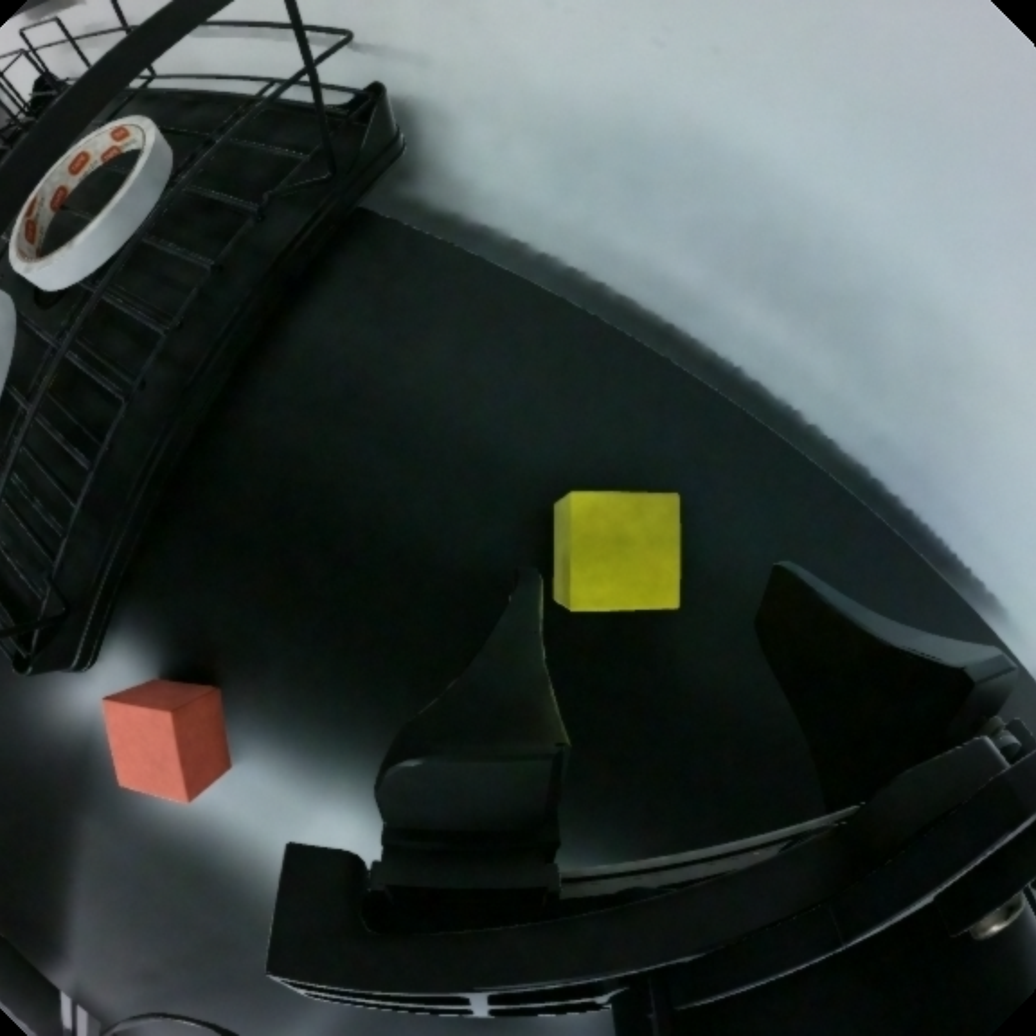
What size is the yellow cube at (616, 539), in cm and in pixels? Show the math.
Real size ≈ 3.4 cm
Edges: (616, 491), (616, 609)
Size in the image = 609 − 491 = 118 px
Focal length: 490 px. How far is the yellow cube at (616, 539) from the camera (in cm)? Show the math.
Depth = focal length × real size ÷ size in the image = 490 × 3.4 ÷ 118 = 14.1 cm
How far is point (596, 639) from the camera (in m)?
0.17
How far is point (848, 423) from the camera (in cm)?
23.0
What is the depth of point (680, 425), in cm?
17.7
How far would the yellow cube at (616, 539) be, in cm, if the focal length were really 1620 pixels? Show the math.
Depth = focal length × real size ÷ size in the image = 1620 × 3.4 ÷ 118 = 46.7 cm
